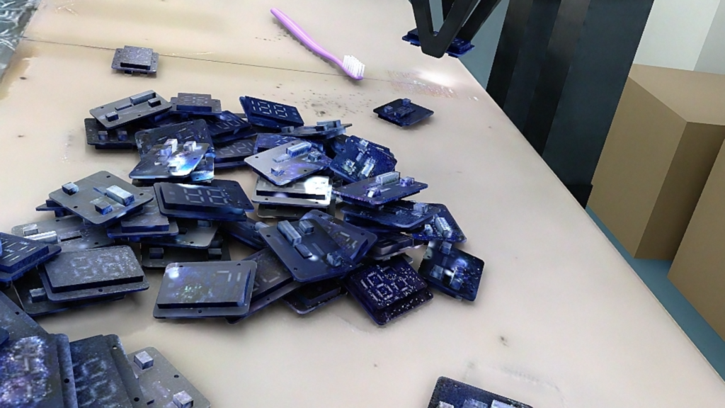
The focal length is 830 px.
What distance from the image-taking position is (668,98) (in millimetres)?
2074

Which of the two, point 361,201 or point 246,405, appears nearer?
point 246,405

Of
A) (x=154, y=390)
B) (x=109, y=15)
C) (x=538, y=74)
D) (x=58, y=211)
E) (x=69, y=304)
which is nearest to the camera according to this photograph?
(x=154, y=390)

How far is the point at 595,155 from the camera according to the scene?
0.90 m

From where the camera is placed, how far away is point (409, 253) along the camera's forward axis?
1.531 feet

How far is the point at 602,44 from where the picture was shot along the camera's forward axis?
829 millimetres

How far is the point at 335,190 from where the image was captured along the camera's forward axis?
43.8 centimetres

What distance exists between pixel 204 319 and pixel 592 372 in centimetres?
18.6

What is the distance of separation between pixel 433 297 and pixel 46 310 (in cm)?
18.9

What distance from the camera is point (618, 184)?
219.8 cm

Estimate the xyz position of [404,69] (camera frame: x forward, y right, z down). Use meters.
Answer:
(0.756, 0.038, -0.123)

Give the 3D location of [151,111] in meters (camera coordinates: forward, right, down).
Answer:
(0.516, -0.132, -0.058)

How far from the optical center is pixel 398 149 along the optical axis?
0.59m

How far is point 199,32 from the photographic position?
2.436 feet

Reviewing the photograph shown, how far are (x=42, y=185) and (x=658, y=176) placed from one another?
1811mm

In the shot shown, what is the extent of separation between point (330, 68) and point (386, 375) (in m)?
0.41
